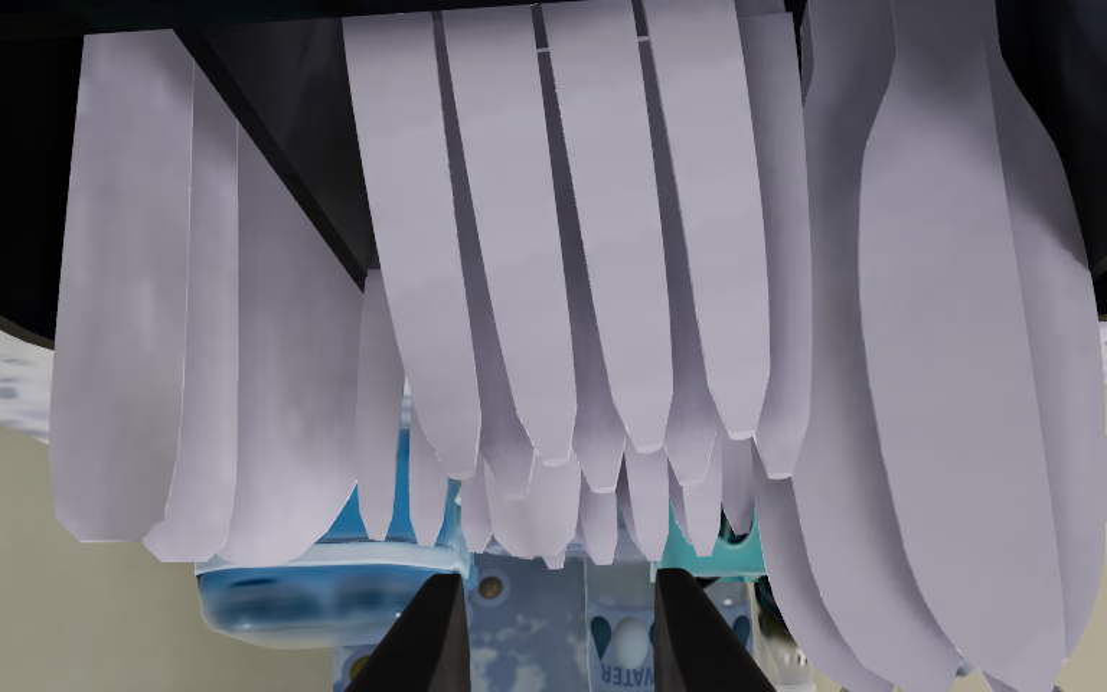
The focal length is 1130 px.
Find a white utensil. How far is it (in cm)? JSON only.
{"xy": [956, 434], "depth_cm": 13.4}
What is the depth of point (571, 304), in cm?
7.7
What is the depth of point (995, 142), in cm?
13.9
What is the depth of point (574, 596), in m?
0.917
